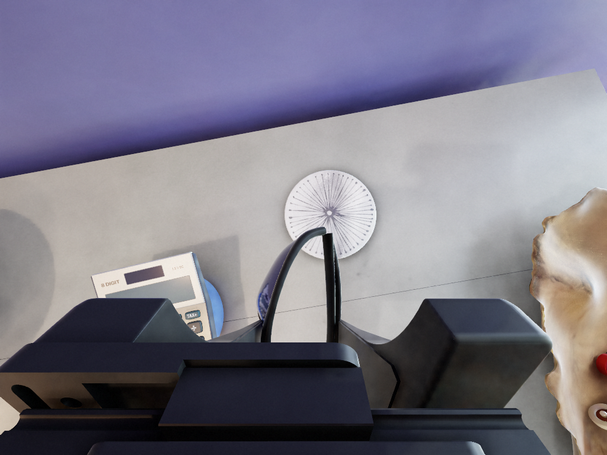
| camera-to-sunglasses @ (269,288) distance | 13.4 cm. |
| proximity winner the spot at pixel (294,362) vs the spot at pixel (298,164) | The spot at pixel (294,362). |
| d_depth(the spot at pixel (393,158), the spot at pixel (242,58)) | 5.3 cm. |
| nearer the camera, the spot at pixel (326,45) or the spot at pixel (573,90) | The spot at pixel (326,45). |
